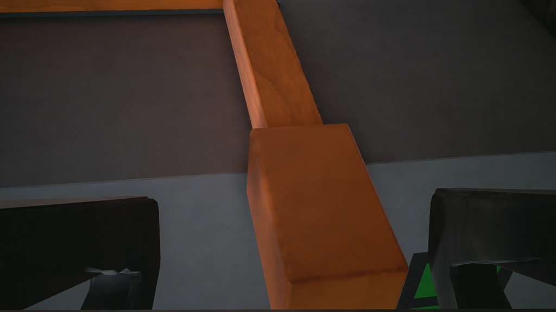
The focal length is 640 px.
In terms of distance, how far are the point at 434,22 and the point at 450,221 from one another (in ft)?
0.370

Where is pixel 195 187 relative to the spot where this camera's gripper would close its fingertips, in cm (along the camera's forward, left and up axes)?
(2.5, 2.0, 0.6)

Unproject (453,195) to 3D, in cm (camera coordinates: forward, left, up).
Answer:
(9.8, -2.7, -0.6)

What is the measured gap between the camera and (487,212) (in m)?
0.083

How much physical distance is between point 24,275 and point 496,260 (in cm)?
5.6

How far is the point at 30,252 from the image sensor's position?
0.187 feet

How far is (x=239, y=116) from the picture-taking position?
15.4cm

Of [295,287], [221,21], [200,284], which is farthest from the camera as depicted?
[221,21]

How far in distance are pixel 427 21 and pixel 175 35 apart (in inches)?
3.07

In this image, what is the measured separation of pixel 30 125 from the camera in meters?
0.146

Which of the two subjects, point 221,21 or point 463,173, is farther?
point 221,21

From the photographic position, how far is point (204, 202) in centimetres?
14.3

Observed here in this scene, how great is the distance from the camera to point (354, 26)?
7.56 inches

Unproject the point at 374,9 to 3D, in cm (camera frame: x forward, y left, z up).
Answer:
(20.1, -3.1, 4.7)

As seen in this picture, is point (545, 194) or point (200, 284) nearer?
point (545, 194)

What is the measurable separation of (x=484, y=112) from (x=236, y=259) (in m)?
0.073

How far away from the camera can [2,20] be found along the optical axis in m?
0.179

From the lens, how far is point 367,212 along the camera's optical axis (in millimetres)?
108

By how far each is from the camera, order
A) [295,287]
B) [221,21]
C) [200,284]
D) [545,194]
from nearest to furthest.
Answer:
1. [545,194]
2. [295,287]
3. [200,284]
4. [221,21]

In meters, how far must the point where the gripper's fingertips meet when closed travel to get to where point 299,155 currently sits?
0.013

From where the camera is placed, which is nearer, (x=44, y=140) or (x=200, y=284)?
(x=44, y=140)

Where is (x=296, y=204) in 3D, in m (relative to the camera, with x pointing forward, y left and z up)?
(0.108, -0.003, -0.008)

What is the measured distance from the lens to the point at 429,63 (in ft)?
0.589

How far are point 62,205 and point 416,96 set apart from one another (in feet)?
0.381

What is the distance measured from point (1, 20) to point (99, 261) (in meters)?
0.126

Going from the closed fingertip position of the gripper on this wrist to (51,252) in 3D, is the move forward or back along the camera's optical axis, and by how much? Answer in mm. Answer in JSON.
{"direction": "back", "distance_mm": 53}

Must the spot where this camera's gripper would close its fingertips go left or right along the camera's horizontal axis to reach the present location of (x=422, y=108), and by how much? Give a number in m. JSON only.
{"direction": "right", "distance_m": 0.035}
